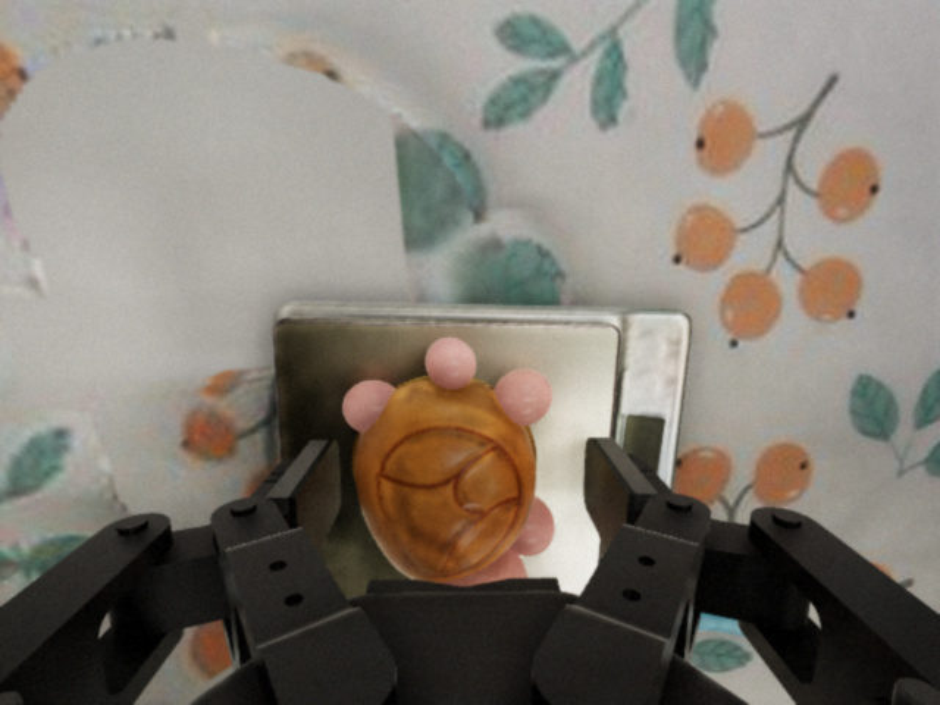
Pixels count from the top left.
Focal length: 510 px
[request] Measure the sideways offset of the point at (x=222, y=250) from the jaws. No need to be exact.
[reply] Looks like 3 inches left.
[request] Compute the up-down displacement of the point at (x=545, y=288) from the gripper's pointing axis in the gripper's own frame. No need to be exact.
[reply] Looks like 2 inches up.
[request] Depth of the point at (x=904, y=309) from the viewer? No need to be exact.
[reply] The depth is 6 inches.
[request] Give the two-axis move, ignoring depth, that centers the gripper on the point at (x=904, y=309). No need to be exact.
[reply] 6 inches right and 2 inches up to line up with the point at (x=904, y=309).
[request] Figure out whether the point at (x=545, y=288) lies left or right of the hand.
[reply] Right, I think.
